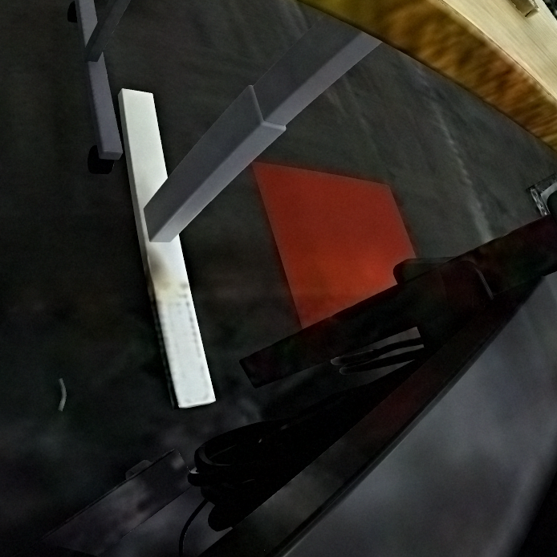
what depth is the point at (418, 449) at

Roughly 82 mm.

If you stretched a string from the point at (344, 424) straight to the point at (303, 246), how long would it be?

Roughly 1138 mm.

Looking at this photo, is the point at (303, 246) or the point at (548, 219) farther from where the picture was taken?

The point at (303, 246).

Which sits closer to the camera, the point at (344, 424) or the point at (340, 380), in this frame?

The point at (344, 424).

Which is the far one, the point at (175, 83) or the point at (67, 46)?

The point at (175, 83).

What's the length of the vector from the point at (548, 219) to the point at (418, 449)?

Roughly 108 mm.

